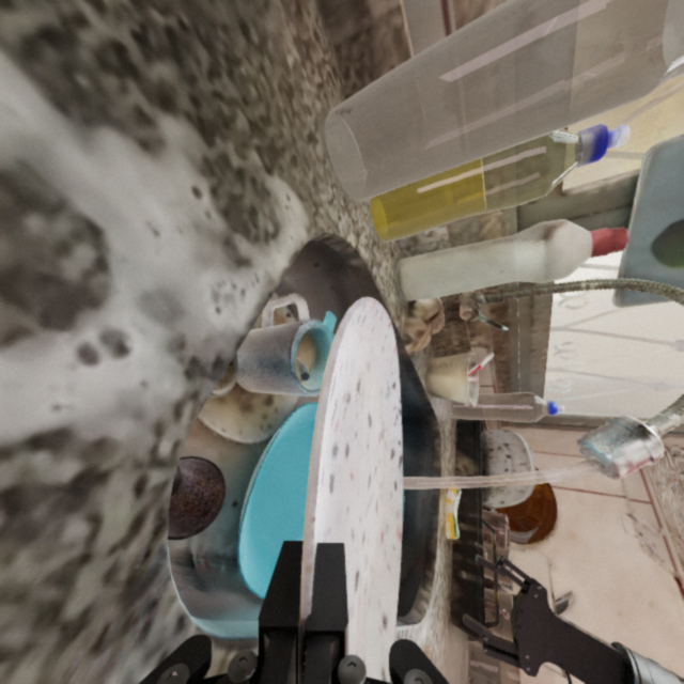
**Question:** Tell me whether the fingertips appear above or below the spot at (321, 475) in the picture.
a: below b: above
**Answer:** a

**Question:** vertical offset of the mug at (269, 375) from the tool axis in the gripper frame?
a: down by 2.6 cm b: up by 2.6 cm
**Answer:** b

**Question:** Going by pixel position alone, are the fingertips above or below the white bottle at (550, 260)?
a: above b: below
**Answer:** b

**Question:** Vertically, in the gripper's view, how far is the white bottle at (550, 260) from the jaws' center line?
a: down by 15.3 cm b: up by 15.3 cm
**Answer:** b

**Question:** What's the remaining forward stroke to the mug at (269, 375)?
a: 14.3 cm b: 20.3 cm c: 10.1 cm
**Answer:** b

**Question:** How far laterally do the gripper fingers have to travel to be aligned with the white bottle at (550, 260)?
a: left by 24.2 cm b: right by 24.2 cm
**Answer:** b

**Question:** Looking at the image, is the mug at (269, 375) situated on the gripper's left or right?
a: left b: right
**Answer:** a

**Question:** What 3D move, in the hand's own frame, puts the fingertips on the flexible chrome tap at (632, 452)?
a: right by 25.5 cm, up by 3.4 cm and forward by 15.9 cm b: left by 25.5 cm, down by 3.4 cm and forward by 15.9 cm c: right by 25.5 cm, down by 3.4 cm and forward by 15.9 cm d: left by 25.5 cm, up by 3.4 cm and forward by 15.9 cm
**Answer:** c

